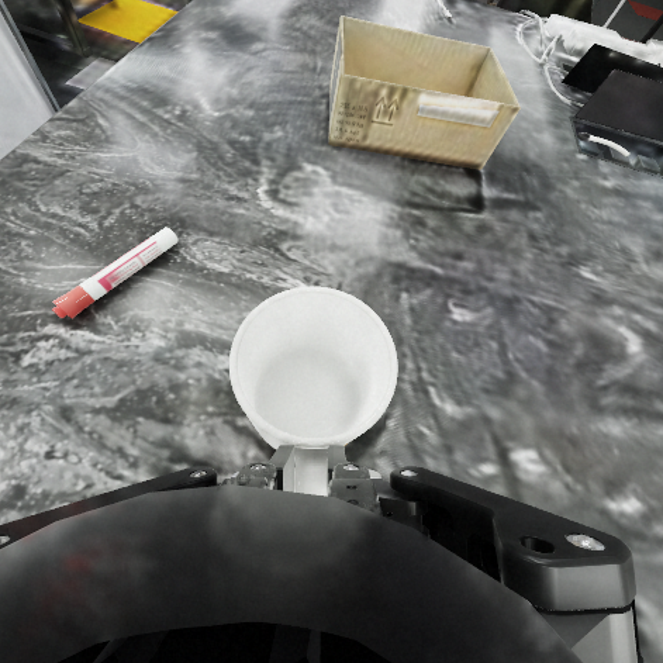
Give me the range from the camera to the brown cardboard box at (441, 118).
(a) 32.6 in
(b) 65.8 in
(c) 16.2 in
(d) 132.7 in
c
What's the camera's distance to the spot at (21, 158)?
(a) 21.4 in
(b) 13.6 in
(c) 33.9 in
b
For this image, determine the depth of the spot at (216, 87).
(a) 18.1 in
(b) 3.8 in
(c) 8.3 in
a
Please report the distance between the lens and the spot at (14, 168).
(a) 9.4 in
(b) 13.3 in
b
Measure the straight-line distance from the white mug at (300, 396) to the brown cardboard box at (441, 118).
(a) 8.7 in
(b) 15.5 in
b
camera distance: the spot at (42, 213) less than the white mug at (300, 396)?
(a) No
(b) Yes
a
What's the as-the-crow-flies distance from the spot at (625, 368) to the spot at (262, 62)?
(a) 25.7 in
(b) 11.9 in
a
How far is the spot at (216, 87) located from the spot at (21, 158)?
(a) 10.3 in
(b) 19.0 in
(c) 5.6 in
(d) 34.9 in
a
